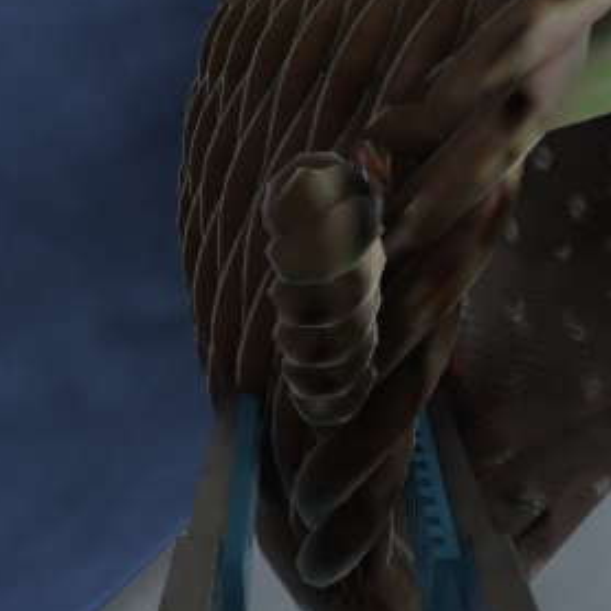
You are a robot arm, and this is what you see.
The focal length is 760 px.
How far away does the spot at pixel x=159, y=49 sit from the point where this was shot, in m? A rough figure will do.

Approximately 0.22 meters.

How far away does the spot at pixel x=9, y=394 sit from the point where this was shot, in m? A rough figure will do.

Approximately 0.23 meters.

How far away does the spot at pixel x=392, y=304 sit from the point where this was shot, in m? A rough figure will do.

Approximately 0.11 meters.

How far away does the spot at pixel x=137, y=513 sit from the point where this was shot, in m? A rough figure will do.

Approximately 0.30 meters.

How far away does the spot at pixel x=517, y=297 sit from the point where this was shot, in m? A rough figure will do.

Approximately 0.31 meters.

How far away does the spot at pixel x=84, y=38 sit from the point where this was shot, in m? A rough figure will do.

Approximately 0.20 meters.

